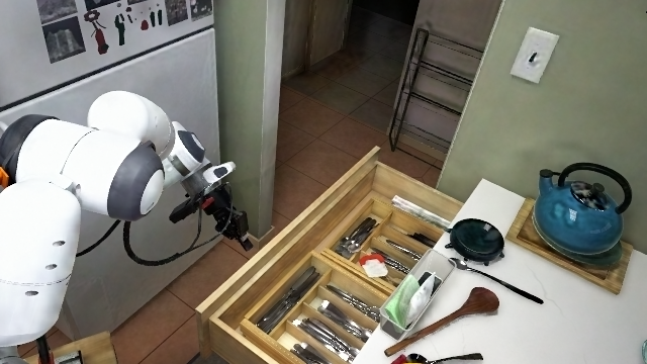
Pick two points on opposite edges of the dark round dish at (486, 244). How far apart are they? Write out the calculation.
Actual span ≈ 13.2 cm
Opposite edges: (450, 242), (504, 242)
Apparent span = 504 - 450 = 54 px
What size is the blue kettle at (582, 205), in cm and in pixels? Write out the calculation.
Actual span ≈ 21.7 cm
Opposite edges: (575, 252), (589, 162)
Apparent span = √((589 - 575)² + (252 - 162)²) = 91 px
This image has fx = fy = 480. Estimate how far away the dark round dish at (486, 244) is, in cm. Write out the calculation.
Depth = focal length · actual span / apparent span = 480 · 13.2 / 54 = 117.3 cm
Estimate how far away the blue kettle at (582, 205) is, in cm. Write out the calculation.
Depth = focal length · actual span / apparent span = 480 · 21.7 / 91 = 114.5 cm
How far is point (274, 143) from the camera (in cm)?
199.6
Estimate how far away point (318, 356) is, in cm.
111.1
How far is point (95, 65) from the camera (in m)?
1.275
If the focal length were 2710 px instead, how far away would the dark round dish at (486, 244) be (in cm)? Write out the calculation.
Depth = focal length · actual span / apparent span = 2710 · 13.2 / 54 = 662.4 cm
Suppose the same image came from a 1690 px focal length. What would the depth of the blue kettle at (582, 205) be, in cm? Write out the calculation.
Depth = focal length · actual span / apparent span = 1690 · 21.7 / 91 = 403.0 cm
